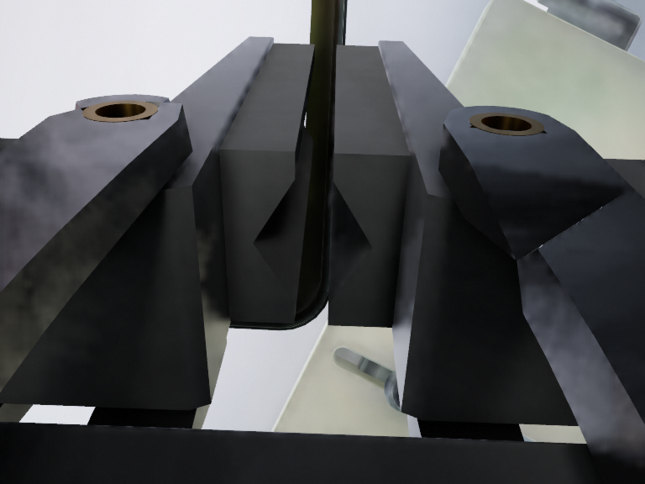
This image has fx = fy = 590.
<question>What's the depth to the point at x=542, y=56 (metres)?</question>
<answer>Roughly 0.177 metres.</answer>
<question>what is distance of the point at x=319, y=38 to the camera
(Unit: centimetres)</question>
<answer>Roughly 11.4 centimetres.</answer>
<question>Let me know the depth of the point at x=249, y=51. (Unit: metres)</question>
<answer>Roughly 0.095 metres.</answer>
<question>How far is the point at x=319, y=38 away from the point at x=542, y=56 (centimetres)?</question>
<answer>Roughly 9.3 centimetres.</answer>
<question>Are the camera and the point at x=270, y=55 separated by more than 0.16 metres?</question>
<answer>No.</answer>
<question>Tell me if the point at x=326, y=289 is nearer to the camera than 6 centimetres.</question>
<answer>No.</answer>
